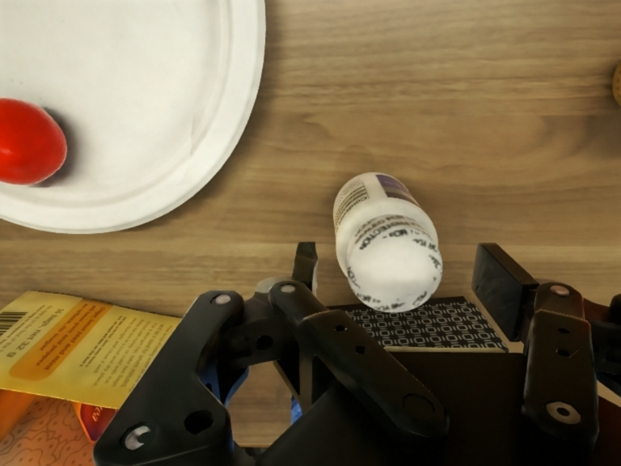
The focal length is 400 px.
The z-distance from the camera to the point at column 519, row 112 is 21.9 cm.
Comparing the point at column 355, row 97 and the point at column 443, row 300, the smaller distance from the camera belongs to the point at column 355, row 97.
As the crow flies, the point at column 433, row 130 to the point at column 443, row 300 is 10.6 cm.
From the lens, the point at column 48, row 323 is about 23.7 cm away.
